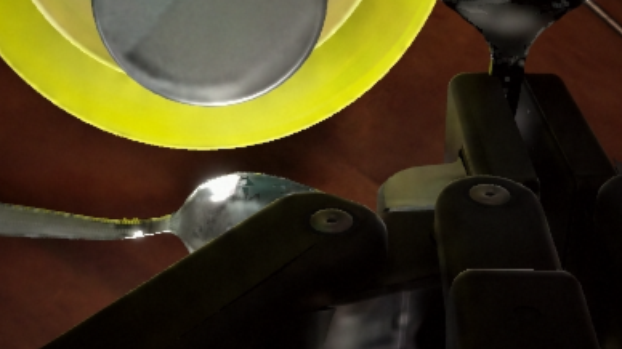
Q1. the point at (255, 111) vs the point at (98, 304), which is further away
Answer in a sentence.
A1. Of the point at (255, 111) and the point at (98, 304), the more distant from the viewpoint is the point at (98, 304).

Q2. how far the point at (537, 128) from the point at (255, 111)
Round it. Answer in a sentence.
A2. The straight-line distance between the point at (537, 128) and the point at (255, 111) is 6 inches.

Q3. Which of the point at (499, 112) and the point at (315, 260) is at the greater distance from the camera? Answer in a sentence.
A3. Depth comparison of the point at (499, 112) and the point at (315, 260): the farther is the point at (499, 112).

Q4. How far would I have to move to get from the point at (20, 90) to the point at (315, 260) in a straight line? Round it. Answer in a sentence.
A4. The vector from the point at (20, 90) to the point at (315, 260) has a length of 9 inches.

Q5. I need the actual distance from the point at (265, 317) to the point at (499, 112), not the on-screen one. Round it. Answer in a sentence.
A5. The estimated distance from the point at (499, 112) to the point at (265, 317) is 2 inches.

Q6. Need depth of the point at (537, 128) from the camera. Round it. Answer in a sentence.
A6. The point at (537, 128) has a depth from the camera of 6 inches.

